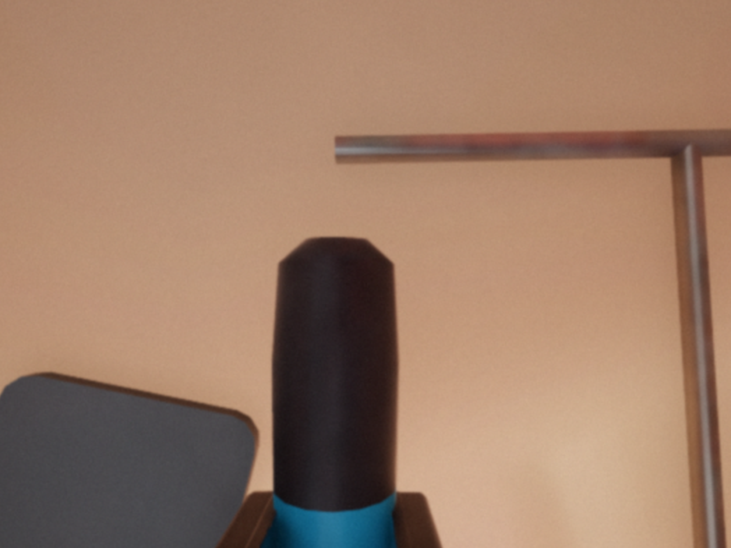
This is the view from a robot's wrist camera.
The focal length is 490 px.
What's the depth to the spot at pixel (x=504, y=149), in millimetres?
120 millimetres
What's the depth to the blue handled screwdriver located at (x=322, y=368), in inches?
2.8 inches
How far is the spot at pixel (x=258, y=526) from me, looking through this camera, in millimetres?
70 millimetres
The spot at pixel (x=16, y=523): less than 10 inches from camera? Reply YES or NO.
YES
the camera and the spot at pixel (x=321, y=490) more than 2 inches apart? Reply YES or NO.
YES
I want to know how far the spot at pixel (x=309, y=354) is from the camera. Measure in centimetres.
7.1 centimetres
